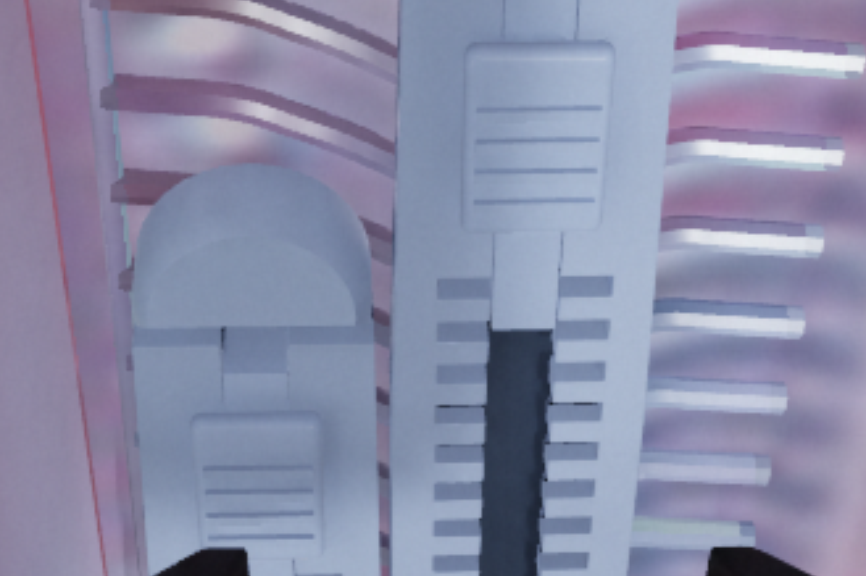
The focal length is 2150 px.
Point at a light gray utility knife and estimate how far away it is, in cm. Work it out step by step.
Position in the image: (511, 385)
Opposite edges: (389, 370), (647, 380)
Size in pixels = √((647 − 389)² + (380 − 370)²) = 258 px
Real size ≈ 2.3 cm
Distance = focal length × real size / size in pixels = 2150 × 2.3 / 258 = 19.2 cm
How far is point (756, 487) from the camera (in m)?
0.228
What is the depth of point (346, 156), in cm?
19.0
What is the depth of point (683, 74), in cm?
19.2
